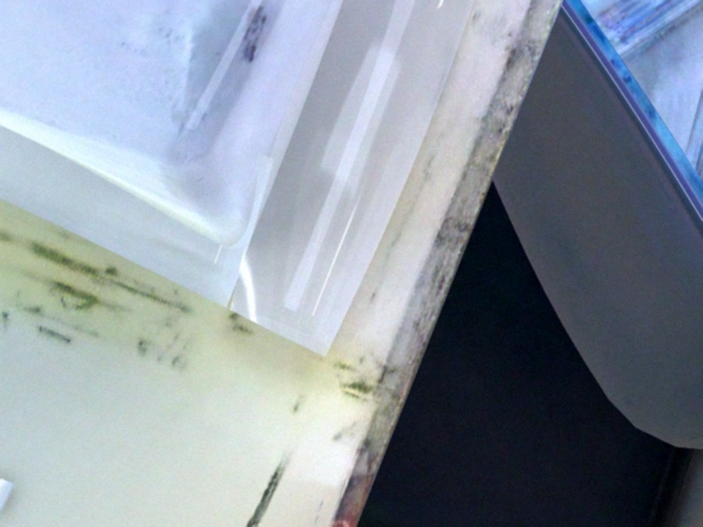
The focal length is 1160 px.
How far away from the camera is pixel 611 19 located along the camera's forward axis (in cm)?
102.7

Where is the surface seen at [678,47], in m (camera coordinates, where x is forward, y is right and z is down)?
(1.025, 0.289, -0.191)

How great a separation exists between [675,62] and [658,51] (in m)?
0.017

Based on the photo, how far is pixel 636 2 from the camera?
102.9cm

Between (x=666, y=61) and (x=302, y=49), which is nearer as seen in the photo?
(x=302, y=49)

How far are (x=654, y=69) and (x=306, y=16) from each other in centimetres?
55.7

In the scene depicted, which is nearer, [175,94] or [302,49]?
[175,94]

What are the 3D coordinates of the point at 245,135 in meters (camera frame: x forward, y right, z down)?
(0.514, -0.047, -0.057)

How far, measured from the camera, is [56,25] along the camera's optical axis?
48.1 centimetres

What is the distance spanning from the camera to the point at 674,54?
3.357 feet

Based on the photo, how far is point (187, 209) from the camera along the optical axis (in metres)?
0.537

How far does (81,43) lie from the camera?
1.565 feet

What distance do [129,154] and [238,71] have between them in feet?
0.183

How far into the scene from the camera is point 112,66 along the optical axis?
1.548ft

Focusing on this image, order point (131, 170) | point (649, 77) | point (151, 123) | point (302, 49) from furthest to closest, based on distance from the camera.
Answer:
point (649, 77) → point (302, 49) → point (131, 170) → point (151, 123)

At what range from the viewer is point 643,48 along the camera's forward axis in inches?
40.37

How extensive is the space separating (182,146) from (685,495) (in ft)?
2.716
